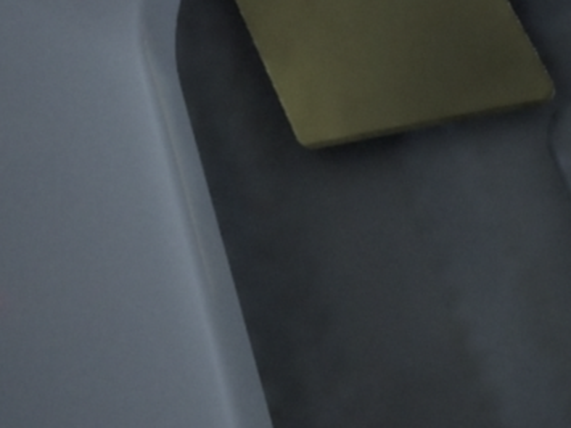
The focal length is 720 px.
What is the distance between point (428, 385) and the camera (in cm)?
9.5

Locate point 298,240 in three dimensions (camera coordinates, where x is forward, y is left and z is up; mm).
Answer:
(103, -2, -4)

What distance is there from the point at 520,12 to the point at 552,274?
0.109 feet

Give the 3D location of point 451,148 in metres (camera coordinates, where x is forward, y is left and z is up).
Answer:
(0.095, -0.021, 0.009)

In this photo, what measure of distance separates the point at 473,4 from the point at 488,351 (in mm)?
43

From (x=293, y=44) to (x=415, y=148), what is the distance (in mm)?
22

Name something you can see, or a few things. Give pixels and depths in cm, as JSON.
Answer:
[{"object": "flat square block", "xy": [361, 47], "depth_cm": 9.6}]

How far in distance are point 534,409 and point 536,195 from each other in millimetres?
25

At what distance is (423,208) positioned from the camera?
0.097 m

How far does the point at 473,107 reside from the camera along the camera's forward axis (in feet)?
0.296

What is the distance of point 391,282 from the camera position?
0.098m

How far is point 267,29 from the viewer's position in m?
0.101

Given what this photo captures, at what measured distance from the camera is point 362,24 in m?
0.096

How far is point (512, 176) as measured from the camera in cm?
9.2

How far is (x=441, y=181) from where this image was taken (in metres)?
0.096
